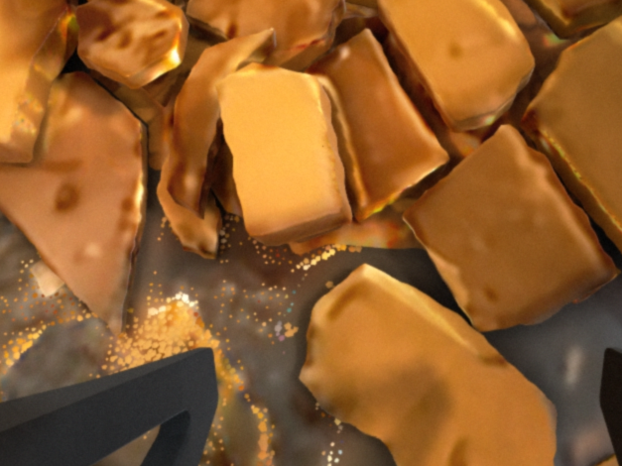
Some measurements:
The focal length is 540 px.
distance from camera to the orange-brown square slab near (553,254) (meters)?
0.138

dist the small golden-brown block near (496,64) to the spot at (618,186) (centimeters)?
5.1

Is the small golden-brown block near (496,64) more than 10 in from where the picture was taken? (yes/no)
No.

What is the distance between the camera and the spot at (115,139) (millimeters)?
199

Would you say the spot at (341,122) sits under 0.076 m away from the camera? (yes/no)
No.

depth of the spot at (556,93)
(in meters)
0.150

